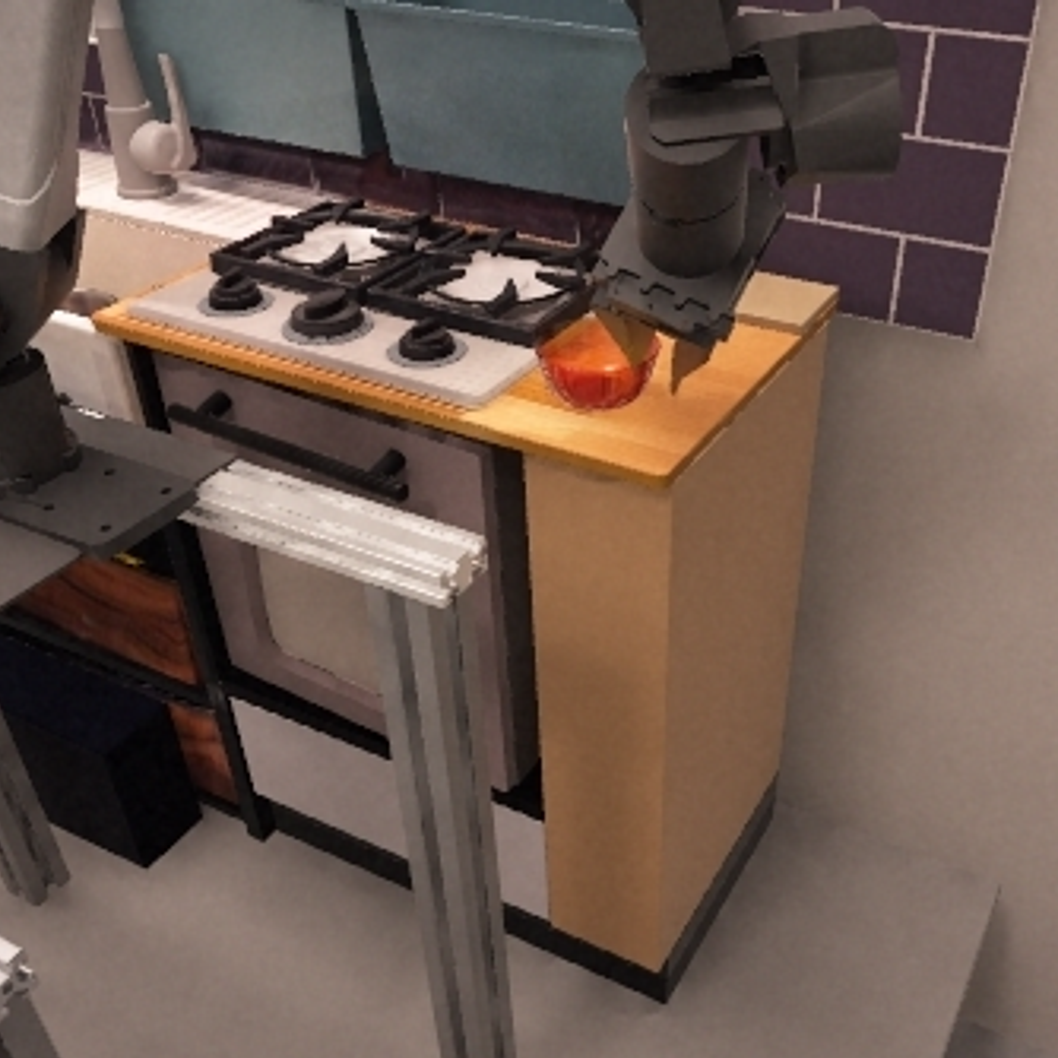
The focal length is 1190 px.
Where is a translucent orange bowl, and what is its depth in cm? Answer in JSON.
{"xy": [593, 359], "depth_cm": 75.7}
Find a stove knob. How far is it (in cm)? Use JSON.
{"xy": [318, 318], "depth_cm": 78.6}
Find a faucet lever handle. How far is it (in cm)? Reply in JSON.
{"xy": [166, 153], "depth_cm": 99.9}
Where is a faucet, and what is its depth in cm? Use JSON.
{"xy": [121, 87], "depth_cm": 97.5}
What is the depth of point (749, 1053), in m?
0.965
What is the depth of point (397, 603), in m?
0.613
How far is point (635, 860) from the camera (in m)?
0.880
